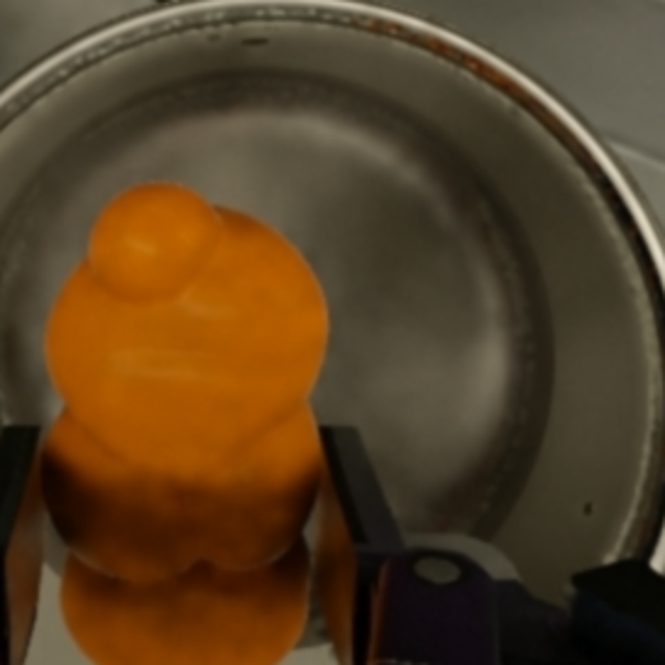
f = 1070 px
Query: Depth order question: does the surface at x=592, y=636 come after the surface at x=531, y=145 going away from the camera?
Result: no
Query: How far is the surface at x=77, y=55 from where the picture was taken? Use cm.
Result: 15.8
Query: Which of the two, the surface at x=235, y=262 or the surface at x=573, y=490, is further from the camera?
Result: surface at x=573, y=490
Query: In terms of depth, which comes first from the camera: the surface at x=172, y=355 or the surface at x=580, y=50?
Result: surface at x=172, y=355
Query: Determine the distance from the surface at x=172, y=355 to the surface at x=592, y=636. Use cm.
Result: 5.7
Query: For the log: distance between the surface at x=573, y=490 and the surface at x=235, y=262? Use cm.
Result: 9.7
